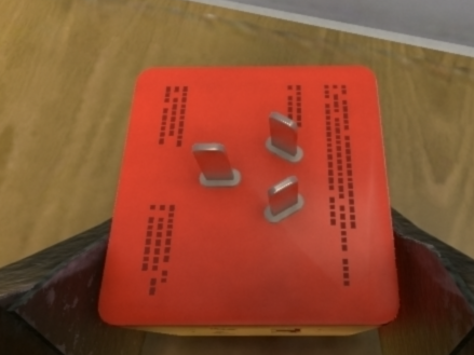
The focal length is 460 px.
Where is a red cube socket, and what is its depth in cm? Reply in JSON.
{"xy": [232, 233], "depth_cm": 9.7}
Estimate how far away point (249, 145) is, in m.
0.11
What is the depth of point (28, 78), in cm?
18.7
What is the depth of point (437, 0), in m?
0.22
